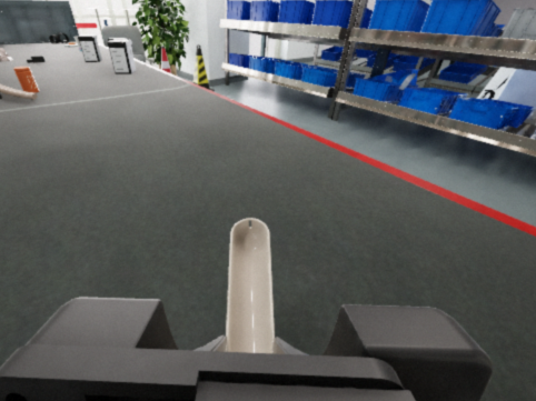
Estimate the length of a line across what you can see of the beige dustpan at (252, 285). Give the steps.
Real size: about 2.8 cm
Opposite edges: (228, 285), (272, 285)
Apparent size = 272 - 228 = 44 px
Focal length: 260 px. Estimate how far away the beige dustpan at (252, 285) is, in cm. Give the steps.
Distance from the camera = focal length * real size / apparent size = 260 * 2.8 / 44 = 16.5 cm
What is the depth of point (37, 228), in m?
0.359
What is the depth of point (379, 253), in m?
0.333
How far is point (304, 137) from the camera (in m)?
0.634
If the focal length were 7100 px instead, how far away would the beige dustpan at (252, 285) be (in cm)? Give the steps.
Distance from the camera = focal length * real size / apparent size = 7100 * 2.8 / 44 = 451.8 cm
